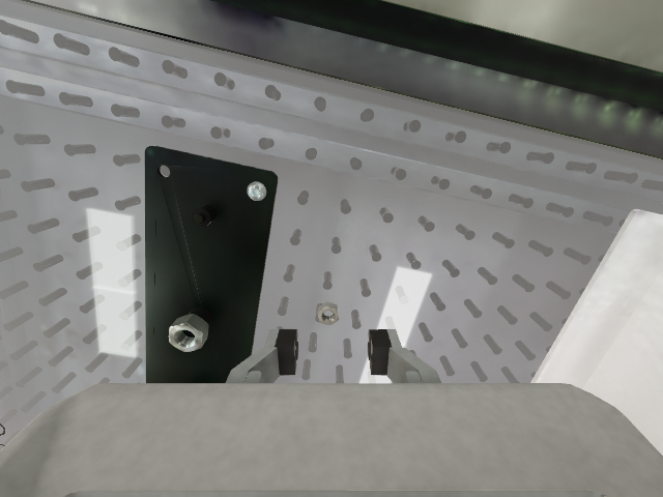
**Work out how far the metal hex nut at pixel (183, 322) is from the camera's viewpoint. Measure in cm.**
16.8 cm

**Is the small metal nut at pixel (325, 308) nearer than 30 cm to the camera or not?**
yes

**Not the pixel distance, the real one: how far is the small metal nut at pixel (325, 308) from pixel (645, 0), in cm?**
20.4 cm

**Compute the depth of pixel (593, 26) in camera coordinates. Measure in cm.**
12.7 cm

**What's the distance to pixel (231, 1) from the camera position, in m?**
0.161 m

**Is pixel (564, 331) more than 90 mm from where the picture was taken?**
yes

